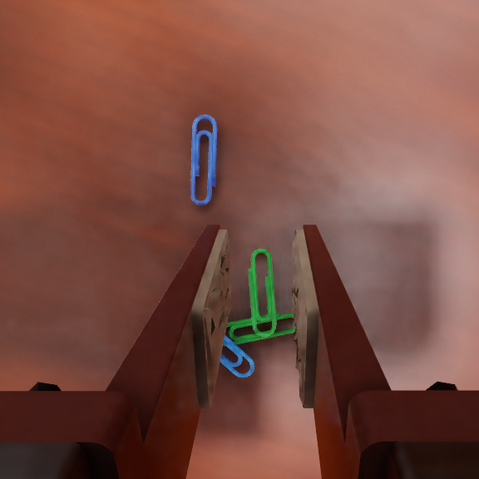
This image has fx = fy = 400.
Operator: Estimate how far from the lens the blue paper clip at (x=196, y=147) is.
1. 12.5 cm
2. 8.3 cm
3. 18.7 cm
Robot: 1. 12.5 cm
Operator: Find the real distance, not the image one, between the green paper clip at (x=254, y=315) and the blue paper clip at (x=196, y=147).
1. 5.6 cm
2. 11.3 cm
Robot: 1. 5.6 cm
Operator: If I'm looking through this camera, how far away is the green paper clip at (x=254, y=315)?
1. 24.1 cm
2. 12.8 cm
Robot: 2. 12.8 cm
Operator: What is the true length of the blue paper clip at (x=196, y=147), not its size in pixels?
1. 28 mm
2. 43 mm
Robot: 1. 28 mm
